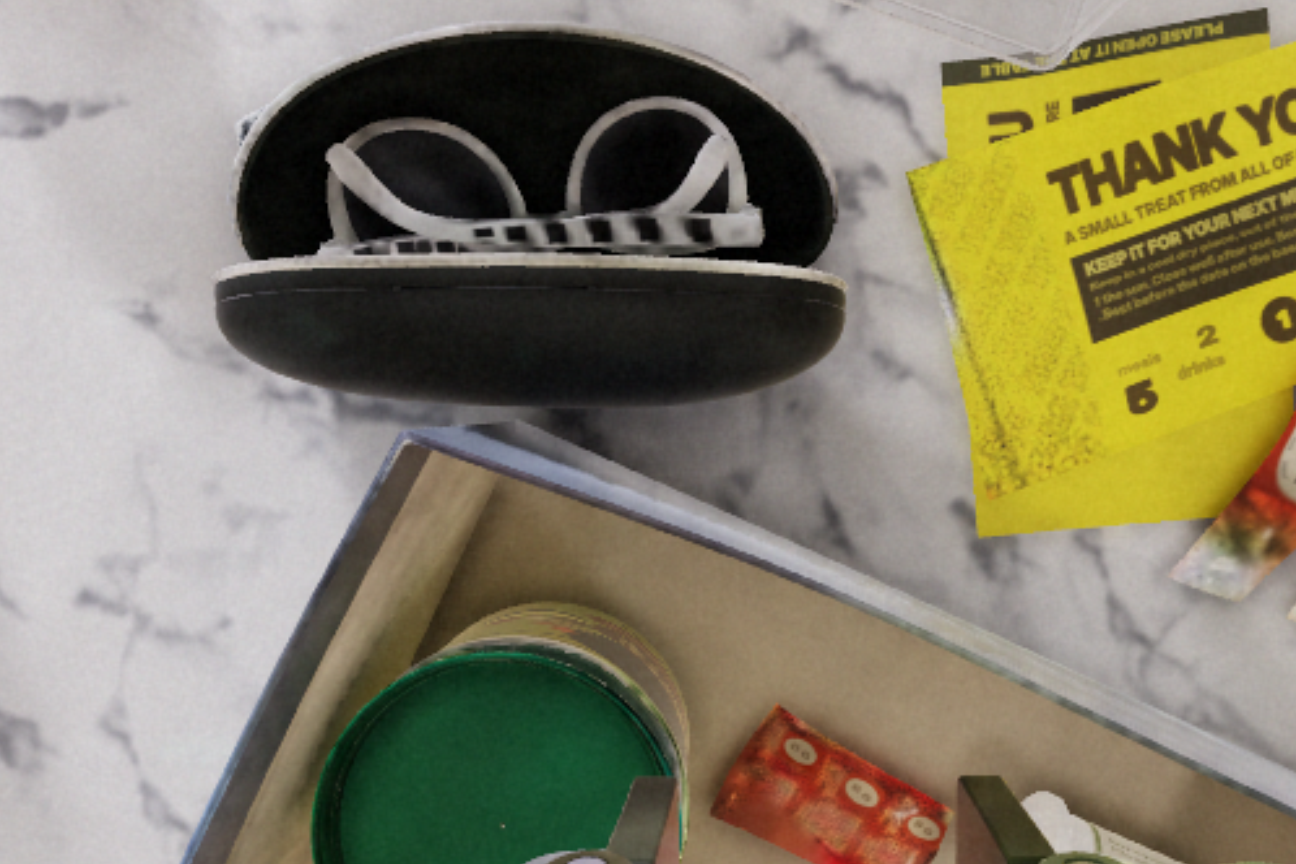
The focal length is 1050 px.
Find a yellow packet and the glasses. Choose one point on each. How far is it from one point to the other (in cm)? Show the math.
Yellow packet: pixel (1216, 446), depth ≈ 32.4 cm
Glasses: pixel (672, 188), depth ≈ 29.7 cm
Gap across the image ≈ 18.0 cm
Depth gap = 32.4 - 29.7 = 2.7 cm
Total distance = sqrt(gap across the image^2 + depth gap^2) = sqrt(18.0^2 + 2.7^2) = 18.2 cm
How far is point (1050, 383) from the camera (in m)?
0.319
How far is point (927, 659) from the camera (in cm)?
32.3
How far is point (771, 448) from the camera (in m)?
0.320
